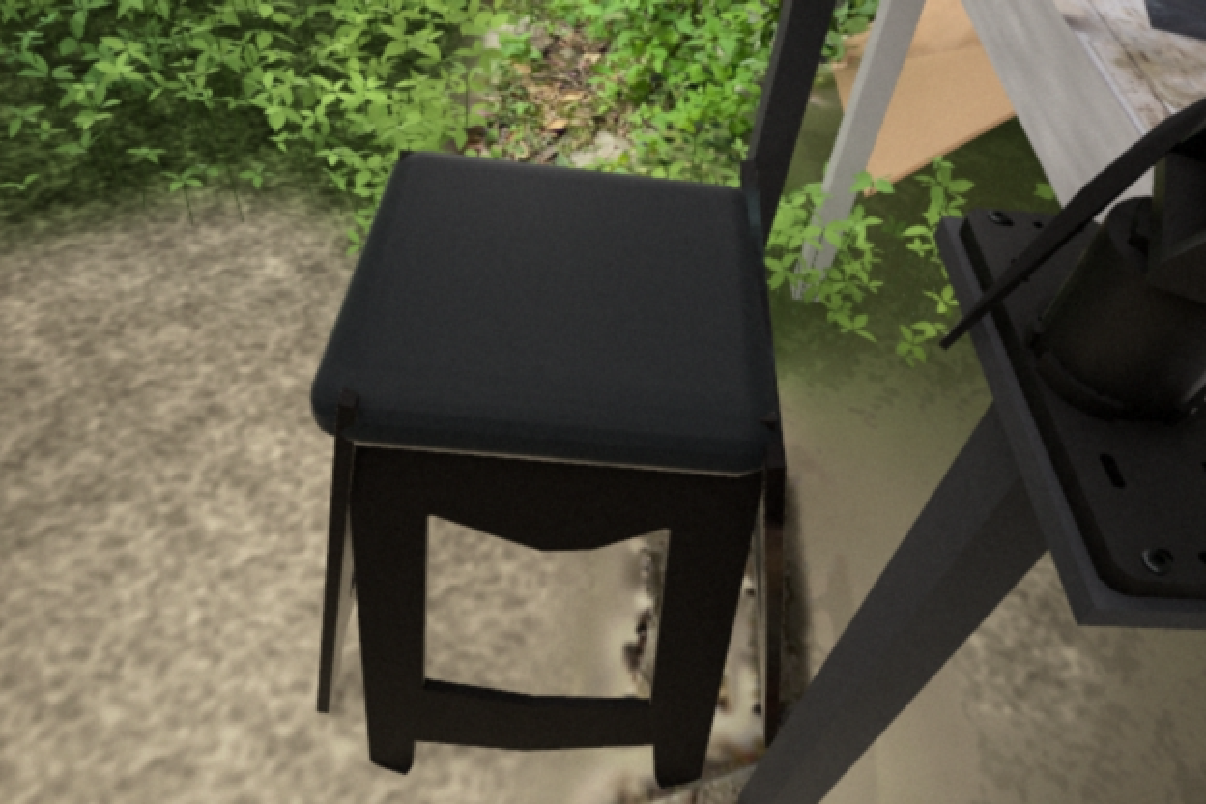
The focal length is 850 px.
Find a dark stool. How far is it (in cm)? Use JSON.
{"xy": [476, 315], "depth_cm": 58.1}
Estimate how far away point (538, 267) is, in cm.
62.2
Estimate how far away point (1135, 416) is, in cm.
31.8
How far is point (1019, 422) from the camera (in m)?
0.330
